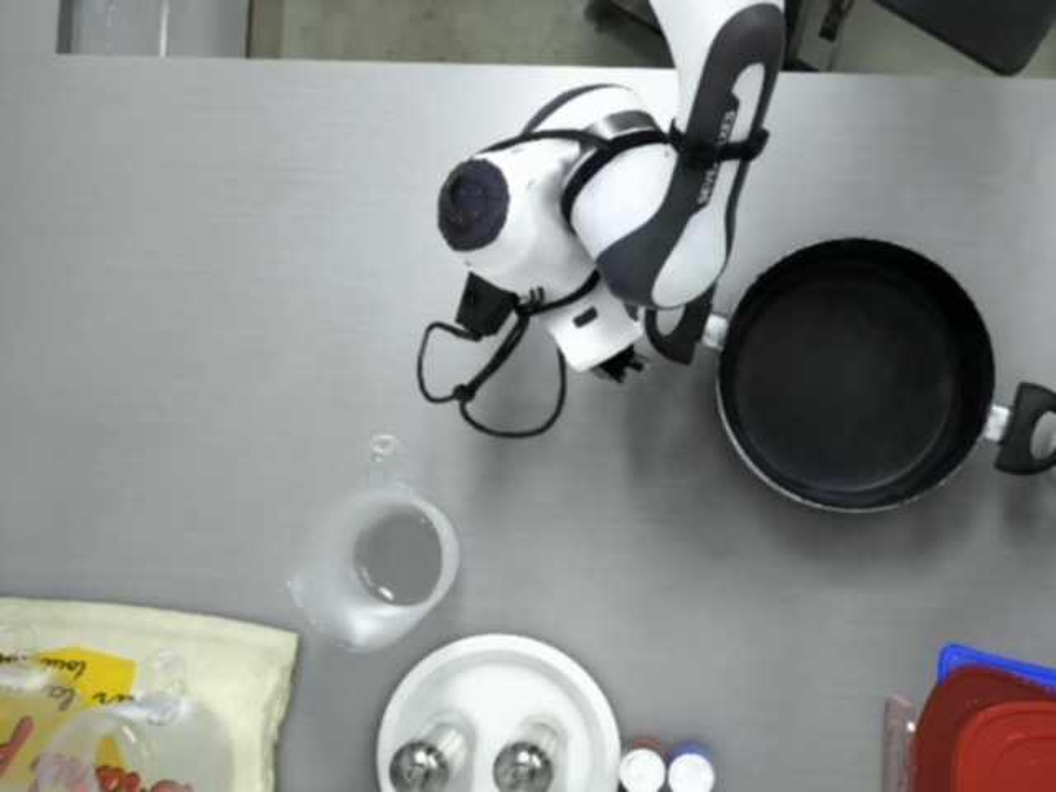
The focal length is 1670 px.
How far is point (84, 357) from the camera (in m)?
1.64
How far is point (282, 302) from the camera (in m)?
1.63
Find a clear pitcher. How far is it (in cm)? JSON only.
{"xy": [383, 560], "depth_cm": 159.1}
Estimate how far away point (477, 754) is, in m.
1.58
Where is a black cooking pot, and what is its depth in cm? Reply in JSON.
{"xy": [850, 377], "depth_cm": 157.5}
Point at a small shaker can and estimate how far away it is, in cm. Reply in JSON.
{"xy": [697, 758], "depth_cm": 147.4}
